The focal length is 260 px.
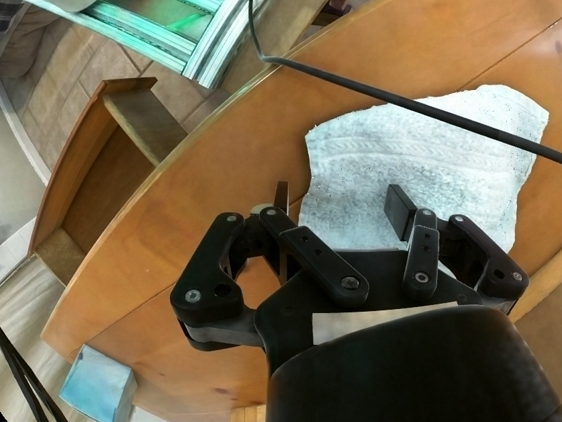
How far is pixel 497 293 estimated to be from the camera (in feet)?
0.237

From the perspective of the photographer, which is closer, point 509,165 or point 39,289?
point 509,165

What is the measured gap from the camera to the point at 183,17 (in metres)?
0.227

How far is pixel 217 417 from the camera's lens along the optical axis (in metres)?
0.466

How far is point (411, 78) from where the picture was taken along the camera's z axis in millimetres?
140

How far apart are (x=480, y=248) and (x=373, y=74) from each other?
12.3cm

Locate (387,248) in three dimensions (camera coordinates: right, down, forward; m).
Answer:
(0.045, 0.016, 0.101)

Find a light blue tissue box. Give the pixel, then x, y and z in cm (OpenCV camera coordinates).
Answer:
(89, 379), at (-35.0, 30.7, 30.4)

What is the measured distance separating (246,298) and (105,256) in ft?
0.518

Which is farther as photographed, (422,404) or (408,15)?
(408,15)

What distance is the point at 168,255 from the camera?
0.722ft

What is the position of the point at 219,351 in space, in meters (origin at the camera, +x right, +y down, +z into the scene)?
(-0.081, 0.181, 0.293)

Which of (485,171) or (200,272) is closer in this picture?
(200,272)

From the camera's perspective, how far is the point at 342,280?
75 mm

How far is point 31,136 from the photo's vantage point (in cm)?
104.1

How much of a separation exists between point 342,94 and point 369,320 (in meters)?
0.136

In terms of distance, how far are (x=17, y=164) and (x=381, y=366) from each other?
186.7cm

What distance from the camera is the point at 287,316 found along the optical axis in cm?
7.2
